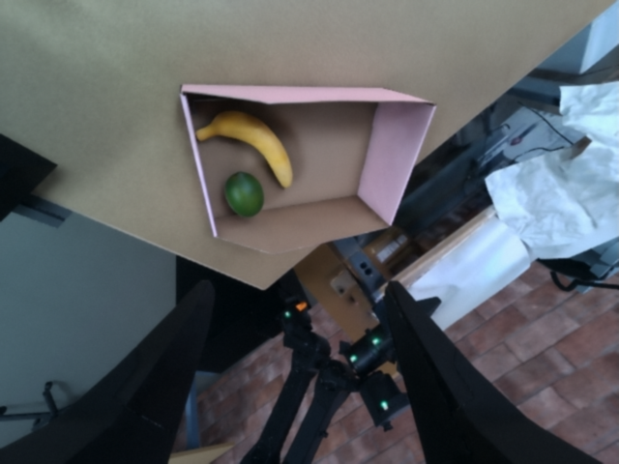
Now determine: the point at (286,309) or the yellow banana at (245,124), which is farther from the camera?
point at (286,309)

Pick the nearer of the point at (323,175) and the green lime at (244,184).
green lime at (244,184)

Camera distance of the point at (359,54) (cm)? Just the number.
35.0

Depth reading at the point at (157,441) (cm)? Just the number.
7.8

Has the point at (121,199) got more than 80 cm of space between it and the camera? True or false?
False.

